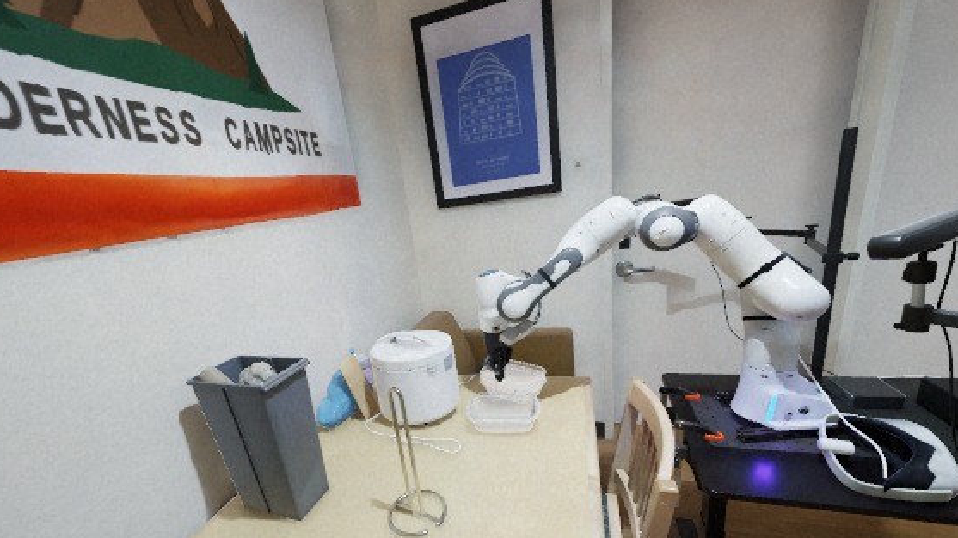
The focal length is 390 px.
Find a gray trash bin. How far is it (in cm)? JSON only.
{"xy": [265, 434], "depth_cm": 83.0}
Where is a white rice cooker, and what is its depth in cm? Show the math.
Pixel: (425, 397)
Opposite edges: (408, 331), (422, 424)
Size in pixels = sqrt((422 - 408)**2 + (424 - 331)**2) = 94 px
Physical size ~ 28.3 cm
Distance = focal length * physical size / size in pixels = 390 * 28.3 / 94 = 117.4 cm
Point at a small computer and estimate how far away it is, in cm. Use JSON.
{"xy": [857, 392], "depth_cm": 106.3}
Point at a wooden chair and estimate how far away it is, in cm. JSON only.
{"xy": [647, 478], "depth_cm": 99.8}
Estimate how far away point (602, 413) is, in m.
2.218
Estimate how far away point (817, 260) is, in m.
1.803
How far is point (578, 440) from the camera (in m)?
1.048
